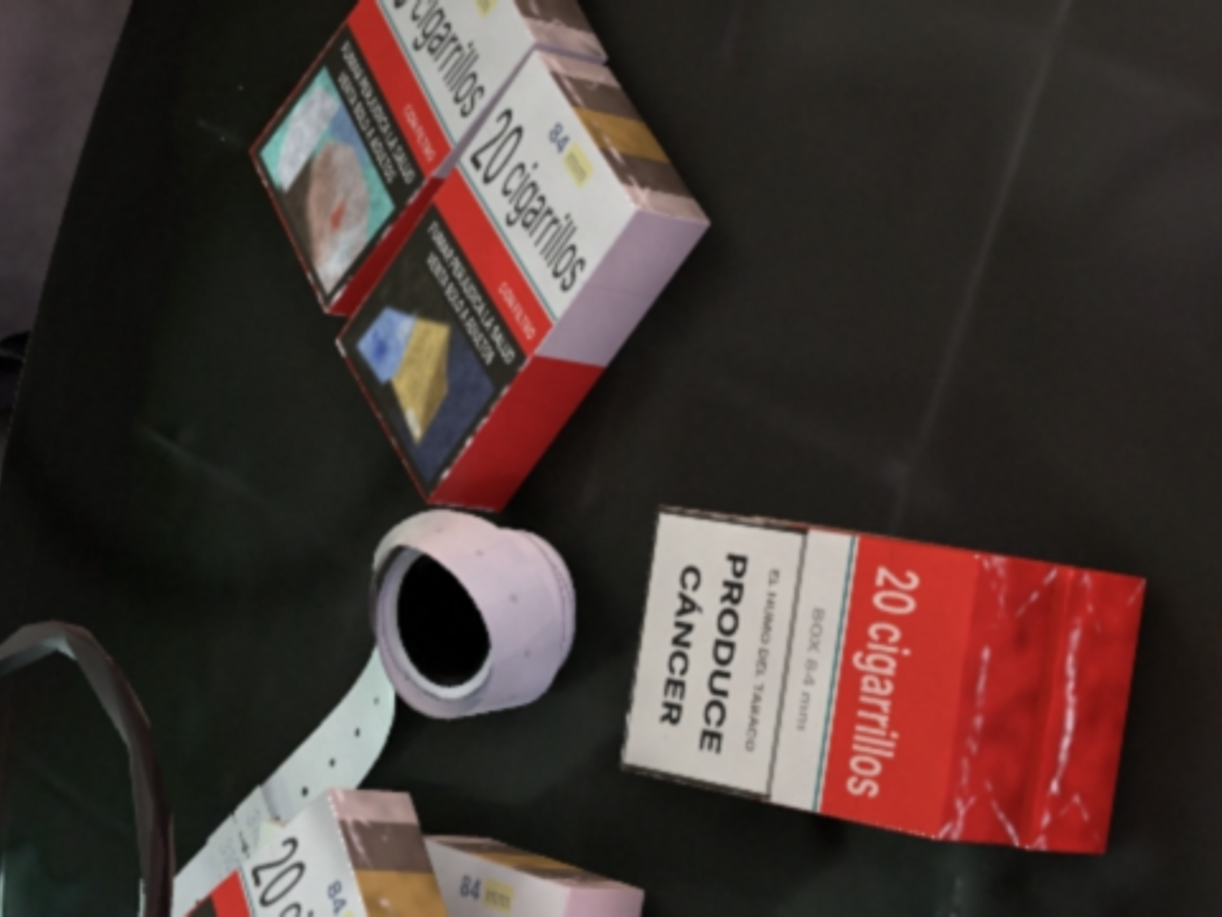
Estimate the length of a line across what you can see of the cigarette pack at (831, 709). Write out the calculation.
True size ≈ 5.4 cm
Endpoints: (816, 812), (858, 535)
Size in the image = √((858 - 816)² + (812 - 535)²) = 280 px
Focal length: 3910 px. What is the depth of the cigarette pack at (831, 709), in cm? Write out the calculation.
Depth = focal length × true size / size in the image = 3910 × 5.4 / 280 = 75.4 cm
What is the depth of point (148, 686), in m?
1.000
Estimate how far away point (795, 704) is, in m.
0.769
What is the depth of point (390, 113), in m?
0.918
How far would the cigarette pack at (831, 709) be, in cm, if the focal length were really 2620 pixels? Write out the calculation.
Depth = focal length × true size / size in the image = 2620 × 5.4 / 280 = 50.5 cm
